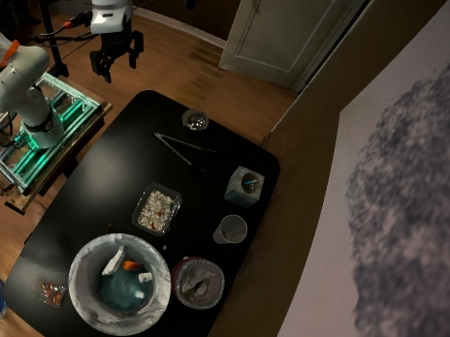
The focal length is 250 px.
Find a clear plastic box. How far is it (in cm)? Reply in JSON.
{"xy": [166, 228], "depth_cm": 88.0}
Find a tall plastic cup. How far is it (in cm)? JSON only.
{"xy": [234, 229], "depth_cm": 91.3}
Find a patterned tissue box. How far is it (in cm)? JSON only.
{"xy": [238, 178], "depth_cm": 93.1}
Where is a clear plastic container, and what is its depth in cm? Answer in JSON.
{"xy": [211, 291], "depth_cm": 86.1}
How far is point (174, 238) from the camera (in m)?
0.934
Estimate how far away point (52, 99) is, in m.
0.939
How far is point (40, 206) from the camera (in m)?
1.491
